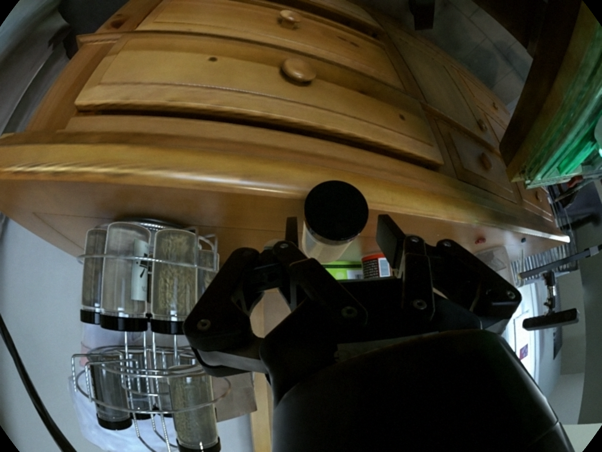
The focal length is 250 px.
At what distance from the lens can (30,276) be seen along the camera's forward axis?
0.412m

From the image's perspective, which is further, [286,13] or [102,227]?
[286,13]

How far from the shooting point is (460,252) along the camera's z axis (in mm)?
112

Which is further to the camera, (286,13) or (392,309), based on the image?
(286,13)

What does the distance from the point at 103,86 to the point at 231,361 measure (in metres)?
0.302

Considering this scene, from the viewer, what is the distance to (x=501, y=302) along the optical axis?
0.248 feet

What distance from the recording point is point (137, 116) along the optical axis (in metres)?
0.210

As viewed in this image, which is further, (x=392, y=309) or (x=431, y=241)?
(x=431, y=241)

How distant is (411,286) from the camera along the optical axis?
85 millimetres

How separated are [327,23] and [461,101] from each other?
481 millimetres

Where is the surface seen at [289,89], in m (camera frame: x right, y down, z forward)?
(-0.014, -0.165, 0.270)

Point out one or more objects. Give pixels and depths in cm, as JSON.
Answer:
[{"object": "wire spice rack", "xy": [178, 361], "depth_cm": 23.3}, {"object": "spice jar", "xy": [128, 284], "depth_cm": 16.3}]

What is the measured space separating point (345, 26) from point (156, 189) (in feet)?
1.900

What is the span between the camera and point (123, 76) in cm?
19.4

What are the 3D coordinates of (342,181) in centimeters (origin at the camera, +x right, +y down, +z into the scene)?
(3.0, -3.1, 17.4)

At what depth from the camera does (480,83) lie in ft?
2.917

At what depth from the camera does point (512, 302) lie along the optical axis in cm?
7.4

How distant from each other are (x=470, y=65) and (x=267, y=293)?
4.400 ft
